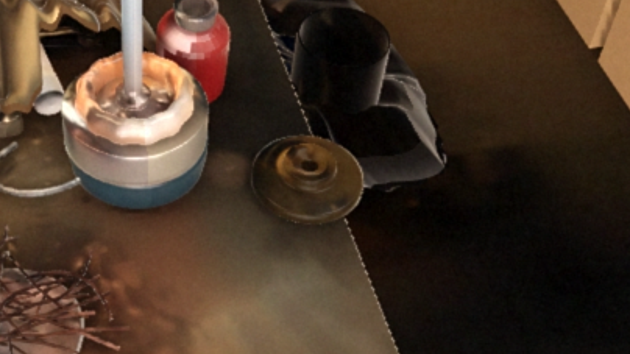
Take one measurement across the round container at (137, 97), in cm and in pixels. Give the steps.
Real size ≈ 10.9 cm
Opposite edges: (63, 141), (183, 70)
Size in the image = sqrt((183 - 63)^2 + (141 - 70)^2) = 139 px
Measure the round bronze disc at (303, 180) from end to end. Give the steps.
Real size ≈ 9.2 cm
Opposite edges: (251, 180), (362, 180)
Size in the image = 362 - 251 = 111 px
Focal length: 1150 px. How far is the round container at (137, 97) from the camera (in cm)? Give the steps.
Depth = focal length * real size / size in the image = 1150 * 10.9 / 139 = 90.2 cm
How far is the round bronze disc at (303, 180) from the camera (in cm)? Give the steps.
Depth = focal length * real size / size in the image = 1150 * 9.2 / 111 = 95.3 cm
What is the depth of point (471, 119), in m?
2.106
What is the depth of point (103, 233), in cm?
90.1
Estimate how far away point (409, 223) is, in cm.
191.8
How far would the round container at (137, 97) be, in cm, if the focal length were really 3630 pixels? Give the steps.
Depth = focal length * real size / size in the image = 3630 * 10.9 / 139 = 284.7 cm
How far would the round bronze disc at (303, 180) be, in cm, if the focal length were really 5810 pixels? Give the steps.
Depth = focal length * real size / size in the image = 5810 * 9.2 / 111 = 481.5 cm
